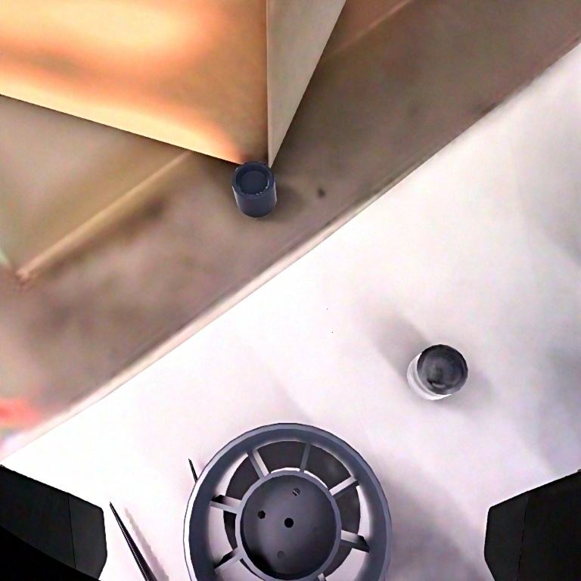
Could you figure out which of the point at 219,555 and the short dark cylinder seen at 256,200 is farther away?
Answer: The short dark cylinder seen at 256,200.
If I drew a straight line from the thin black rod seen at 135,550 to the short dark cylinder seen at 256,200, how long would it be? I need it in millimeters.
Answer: 134mm.
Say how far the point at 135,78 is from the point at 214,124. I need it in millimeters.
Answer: 33mm.
